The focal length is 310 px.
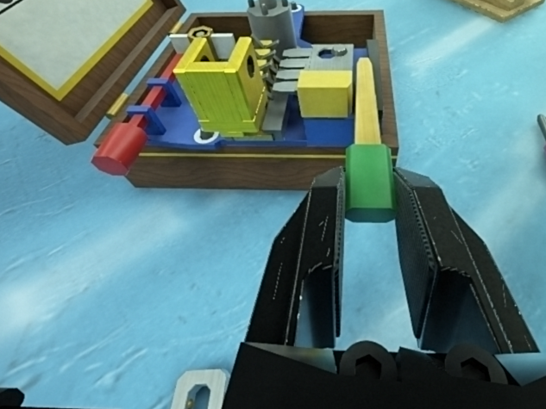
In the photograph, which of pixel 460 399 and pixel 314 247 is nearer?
pixel 460 399

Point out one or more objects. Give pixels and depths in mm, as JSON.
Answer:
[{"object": "comb", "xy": [324, 76], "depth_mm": 119}, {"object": "yellow toothed block", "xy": [234, 96], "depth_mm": 110}]

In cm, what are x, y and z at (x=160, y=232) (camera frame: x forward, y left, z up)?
(20.0, 6.0, -1.2)

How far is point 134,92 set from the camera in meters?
0.20

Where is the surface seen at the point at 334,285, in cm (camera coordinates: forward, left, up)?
(6.3, -1.4, -1.5)

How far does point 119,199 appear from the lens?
220 mm

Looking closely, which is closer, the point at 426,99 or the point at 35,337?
the point at 35,337

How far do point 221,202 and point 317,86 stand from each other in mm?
107

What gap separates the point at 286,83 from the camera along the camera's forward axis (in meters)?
0.14

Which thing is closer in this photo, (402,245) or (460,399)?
(460,399)

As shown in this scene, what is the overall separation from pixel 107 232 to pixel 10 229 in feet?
0.20

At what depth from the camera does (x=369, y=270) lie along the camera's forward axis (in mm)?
159

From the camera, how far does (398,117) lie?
0.21m

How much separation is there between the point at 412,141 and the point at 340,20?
0.12 m

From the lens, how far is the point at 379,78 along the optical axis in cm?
12.9

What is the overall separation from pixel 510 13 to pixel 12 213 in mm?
436

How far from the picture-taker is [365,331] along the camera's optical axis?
0.480ft

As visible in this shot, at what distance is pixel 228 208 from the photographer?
0.20 m
